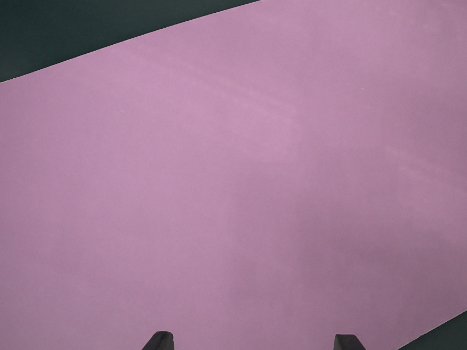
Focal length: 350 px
Query: How far should you strafe to line up with the spot at (130, 149)? I need it in cm. Reply in plain English.
Result: Measured left/right from the fingertips, the spot at (130, 149) sits 7.8 centimeters left.
Query: aligned with the spot at (87, 112) within 5 centimeters? Yes or no?
Result: No
Query: In the approach direction, what's the distance between the fingertips and the spot at (130, 149)? I need it in cm. Reply in plain English.
Result: The remaining forward travel before the fingers are even with the spot at (130, 149) is 13.8 centimeters.
Query: What vertical jog, in the gripper's frame, puts the fingertips in line with the spot at (130, 149)? I need it in cm. Reply in plain English.
Result: In the end effector frame, the vertical misalignment between the approach axis and the spot at (130, 149) is 0.2 centimeters up.
Query: After going 6.6 centimeters forward, am I still short of the spot at (87, 112)? Yes or no?
Result: Yes
